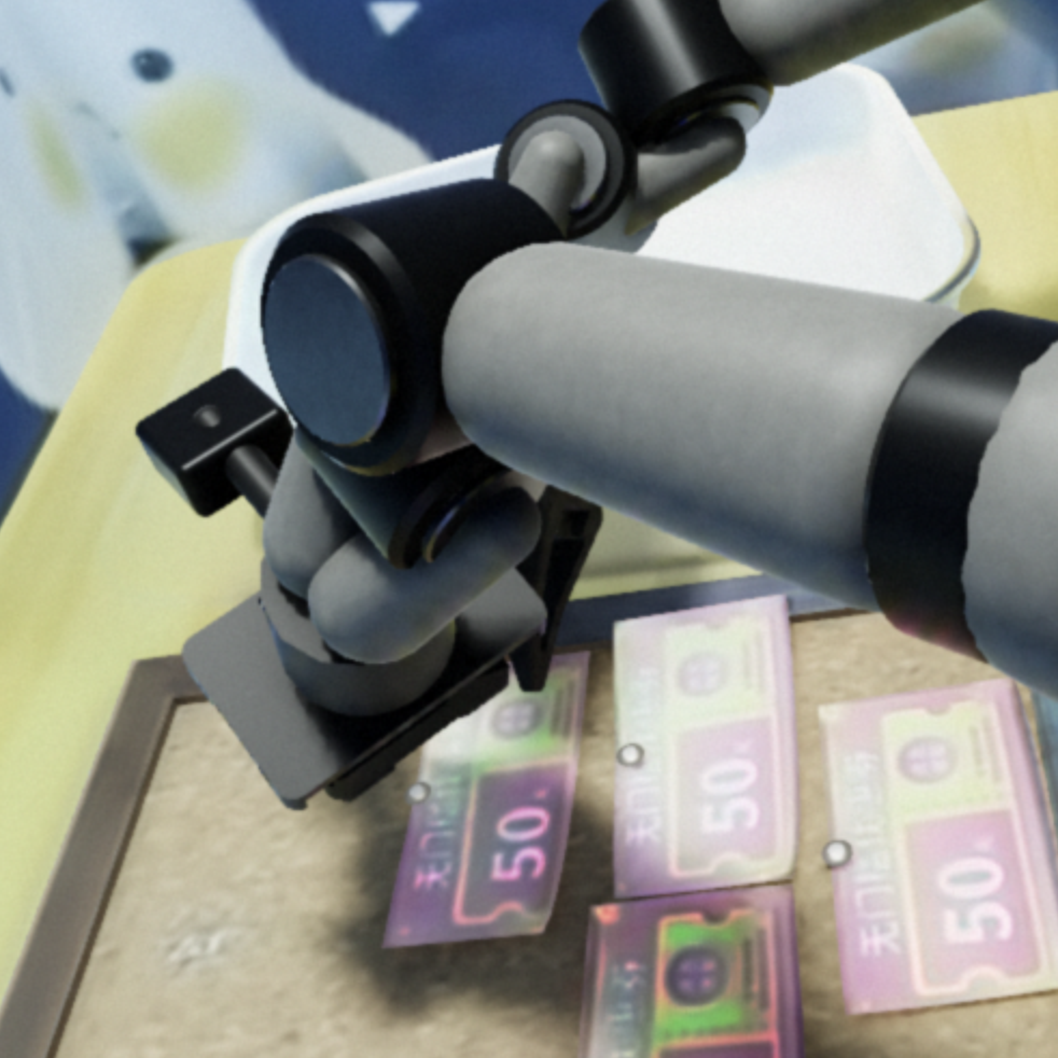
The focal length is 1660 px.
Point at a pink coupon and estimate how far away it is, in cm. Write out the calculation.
Location: (714, 785)
Endpoints: (614, 746), (797, 746)
Size in the image = 797 − 614 = 183 px
Physical size ≈ 7.1 cm
Depth = focal length × physical size ÷ size in the image = 1660 × 7.1 ÷ 183 = 64.4 cm
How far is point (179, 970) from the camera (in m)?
0.598
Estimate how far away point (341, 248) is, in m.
0.379
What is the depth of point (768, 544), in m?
0.314
